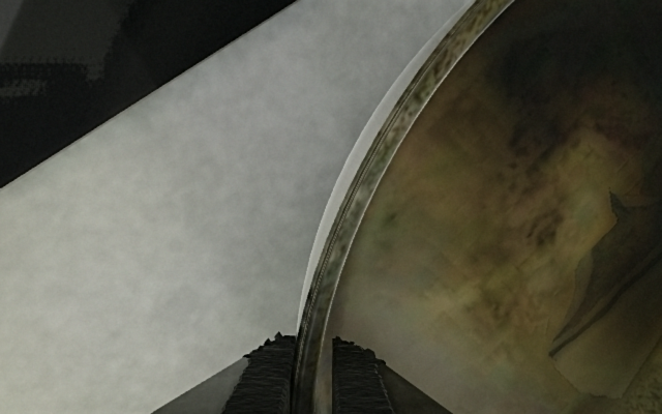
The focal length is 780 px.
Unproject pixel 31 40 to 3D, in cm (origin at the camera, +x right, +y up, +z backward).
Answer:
(-6.5, 3.6, -16.9)

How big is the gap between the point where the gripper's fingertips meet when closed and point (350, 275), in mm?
19

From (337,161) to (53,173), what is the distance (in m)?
0.08

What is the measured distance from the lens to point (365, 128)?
0.16 meters

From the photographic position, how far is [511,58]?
0.19 meters

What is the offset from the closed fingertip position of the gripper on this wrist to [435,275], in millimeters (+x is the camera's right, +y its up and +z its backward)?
(31, 14, -23)

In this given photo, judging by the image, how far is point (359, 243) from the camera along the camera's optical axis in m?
0.18

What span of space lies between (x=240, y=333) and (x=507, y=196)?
86mm

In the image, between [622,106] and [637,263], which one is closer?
[622,106]

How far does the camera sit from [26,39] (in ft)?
0.55

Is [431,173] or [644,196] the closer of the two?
[431,173]

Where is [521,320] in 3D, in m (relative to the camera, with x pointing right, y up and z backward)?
(0.056, -0.033, -0.227)

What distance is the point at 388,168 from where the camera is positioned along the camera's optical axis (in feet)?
0.59

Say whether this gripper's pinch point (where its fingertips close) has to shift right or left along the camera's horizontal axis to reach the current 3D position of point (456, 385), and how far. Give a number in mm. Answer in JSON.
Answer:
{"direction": "right", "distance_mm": 39}

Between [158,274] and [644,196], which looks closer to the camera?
[158,274]

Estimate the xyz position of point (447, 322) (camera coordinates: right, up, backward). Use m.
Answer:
(0.031, -0.031, -0.211)

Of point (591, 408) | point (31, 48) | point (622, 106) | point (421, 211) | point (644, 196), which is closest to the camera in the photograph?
point (31, 48)

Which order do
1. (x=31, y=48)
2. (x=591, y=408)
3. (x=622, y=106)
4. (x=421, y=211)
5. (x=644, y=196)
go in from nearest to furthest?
(x=31, y=48), (x=421, y=211), (x=622, y=106), (x=644, y=196), (x=591, y=408)

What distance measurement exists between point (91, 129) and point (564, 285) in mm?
141

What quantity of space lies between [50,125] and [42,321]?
0.166ft

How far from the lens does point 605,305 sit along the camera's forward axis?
0.807ft

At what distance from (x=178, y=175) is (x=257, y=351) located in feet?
0.20

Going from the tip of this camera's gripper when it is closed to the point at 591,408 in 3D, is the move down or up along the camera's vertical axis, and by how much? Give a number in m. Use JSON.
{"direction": "down", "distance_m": 0.036}

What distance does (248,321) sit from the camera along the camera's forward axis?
227 mm

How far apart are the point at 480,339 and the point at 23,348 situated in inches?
4.79

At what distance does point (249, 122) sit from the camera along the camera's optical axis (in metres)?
0.21

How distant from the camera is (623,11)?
201 millimetres
